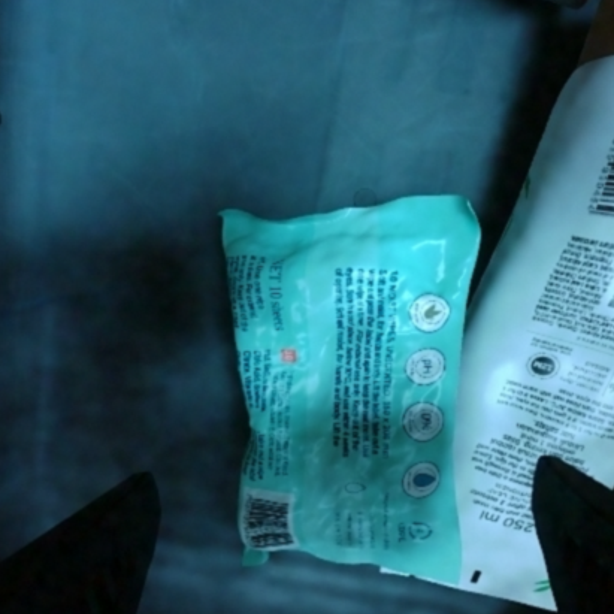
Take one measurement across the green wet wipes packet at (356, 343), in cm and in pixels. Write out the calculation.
True size ≈ 12.2 cm
Edge pixels: (348, 207), (370, 562)
Size in the image = √((370 - 348)² + (562 - 207)²) = 356 px
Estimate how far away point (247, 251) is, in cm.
12.2
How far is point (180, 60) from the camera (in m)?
0.128
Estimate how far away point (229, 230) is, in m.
0.131
